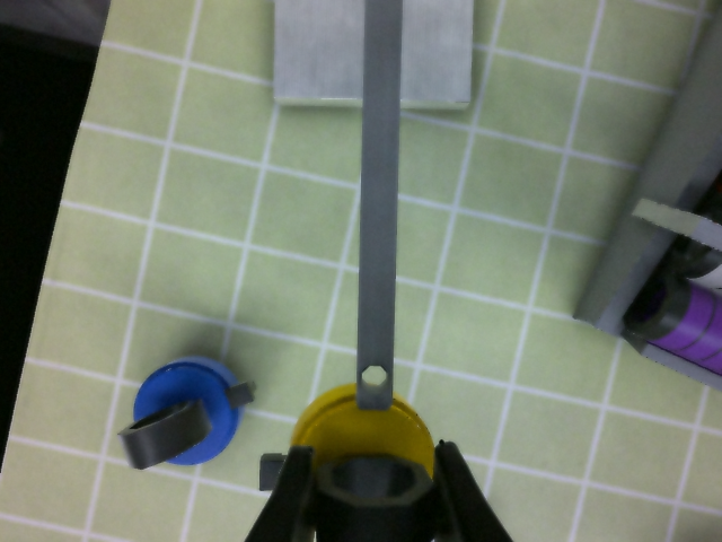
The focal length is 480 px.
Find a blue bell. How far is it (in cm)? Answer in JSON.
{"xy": [176, 430], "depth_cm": 17.7}
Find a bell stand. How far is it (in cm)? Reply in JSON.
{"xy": [332, 60], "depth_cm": 21.7}
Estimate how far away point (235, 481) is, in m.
0.237
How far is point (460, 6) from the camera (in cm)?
21.7
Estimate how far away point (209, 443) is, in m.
0.206
